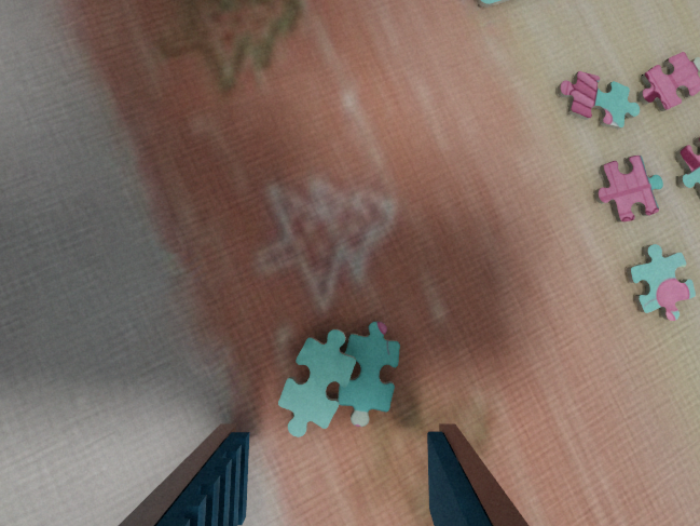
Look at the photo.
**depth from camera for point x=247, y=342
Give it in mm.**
78 mm

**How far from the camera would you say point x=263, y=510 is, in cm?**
7.9 cm

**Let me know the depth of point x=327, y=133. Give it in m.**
0.079 m

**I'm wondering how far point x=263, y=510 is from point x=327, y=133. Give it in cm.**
10.8 cm

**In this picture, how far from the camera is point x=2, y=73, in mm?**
74 mm

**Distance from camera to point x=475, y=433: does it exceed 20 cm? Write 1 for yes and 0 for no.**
0

